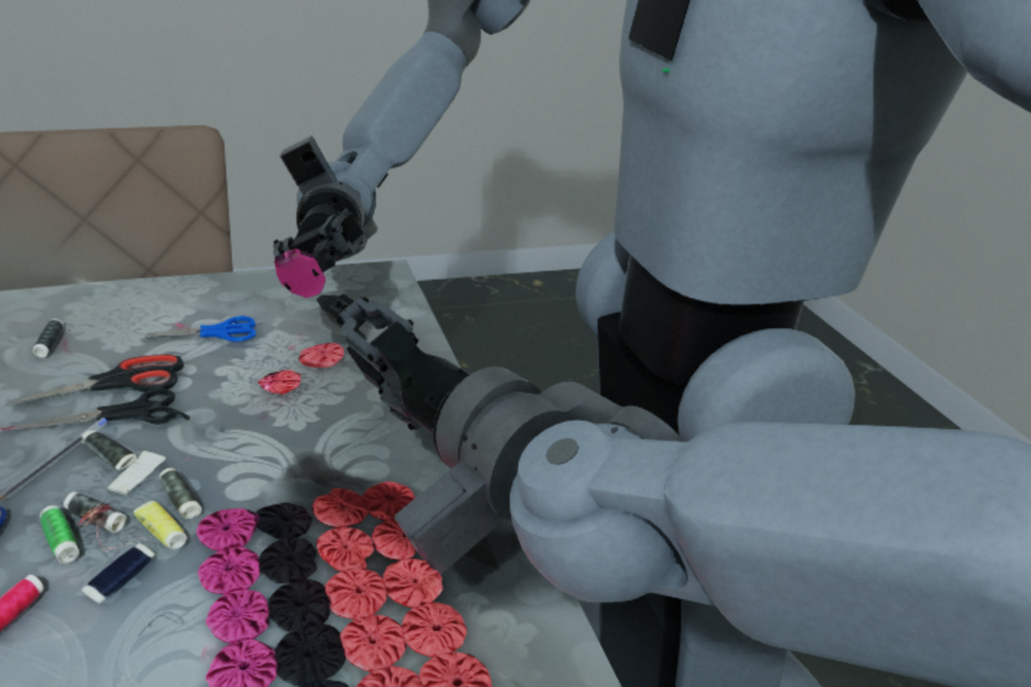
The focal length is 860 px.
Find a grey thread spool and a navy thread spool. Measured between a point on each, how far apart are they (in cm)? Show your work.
Grey thread spool: pixel (89, 513), depth ≈ 73.6 cm
Navy thread spool: pixel (115, 573), depth ≈ 69.4 cm
Offset across the image ≈ 5.2 cm
Depth offset = 73.6 − 69.4 = 4.2 cm
Straight-line distance = √(offset across the image² + depth offset²) = √(5.2² + 4.2²) = 6.7 cm
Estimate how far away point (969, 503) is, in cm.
32.9
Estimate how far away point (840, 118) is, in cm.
58.5
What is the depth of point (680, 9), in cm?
61.8
